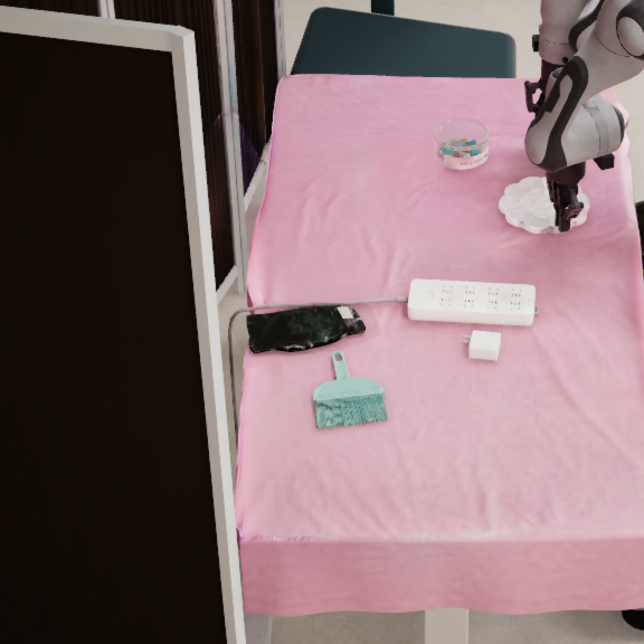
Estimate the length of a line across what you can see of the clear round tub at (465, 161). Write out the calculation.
Physical span ≈ 10.8 cm
Edges: (434, 156), (488, 155)
Span in the image = sqrt((488 - 434)^2 + (156 - 155)^2) = 54 px
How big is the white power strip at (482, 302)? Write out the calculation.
Physical span ≈ 24.6 cm
Edges: (403, 298), (538, 305)
Span in the image = sqrt((538 - 403)^2 + (305 - 298)^2) = 135 px
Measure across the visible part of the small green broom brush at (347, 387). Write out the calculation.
Physical span ≈ 11.7 cm
Edges: (313, 392), (379, 384)
Span in the image = sqrt((379 - 313)^2 + (392 - 384)^2) = 66 px
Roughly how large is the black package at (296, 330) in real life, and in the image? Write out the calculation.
Physical span ≈ 25.9 cm
Edges: (234, 338), (376, 320)
Span in the image = sqrt((376 - 234)^2 + (338 - 320)^2) = 143 px
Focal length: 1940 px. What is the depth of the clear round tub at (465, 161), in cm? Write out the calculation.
Distance from the camera = focal length * physical span / span in the image = 1940 * 10.8 / 54 = 388.0 cm
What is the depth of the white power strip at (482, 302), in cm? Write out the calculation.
Distance from the camera = focal length * physical span / span in the image = 1940 * 24.6 / 135 = 353.5 cm
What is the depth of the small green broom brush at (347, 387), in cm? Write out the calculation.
Distance from the camera = focal length * physical span / span in the image = 1940 * 11.7 / 66 = 343.9 cm
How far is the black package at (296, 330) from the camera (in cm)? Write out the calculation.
Distance from the camera = focal length * physical span / span in the image = 1940 * 25.9 / 143 = 351.4 cm
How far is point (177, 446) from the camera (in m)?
2.778
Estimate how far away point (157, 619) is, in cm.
302.7
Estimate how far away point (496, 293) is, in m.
3.528
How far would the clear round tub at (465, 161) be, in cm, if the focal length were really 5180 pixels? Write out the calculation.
Distance from the camera = focal length * physical span / span in the image = 5180 * 10.8 / 54 = 1036.0 cm
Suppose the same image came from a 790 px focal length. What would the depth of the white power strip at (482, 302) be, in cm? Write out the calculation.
Distance from the camera = focal length * physical span / span in the image = 790 * 24.6 / 135 = 144.0 cm
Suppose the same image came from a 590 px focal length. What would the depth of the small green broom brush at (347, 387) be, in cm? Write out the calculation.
Distance from the camera = focal length * physical span / span in the image = 590 * 11.7 / 66 = 104.6 cm
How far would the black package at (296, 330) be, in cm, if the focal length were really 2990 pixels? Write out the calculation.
Distance from the camera = focal length * physical span / span in the image = 2990 * 25.9 / 143 = 541.5 cm
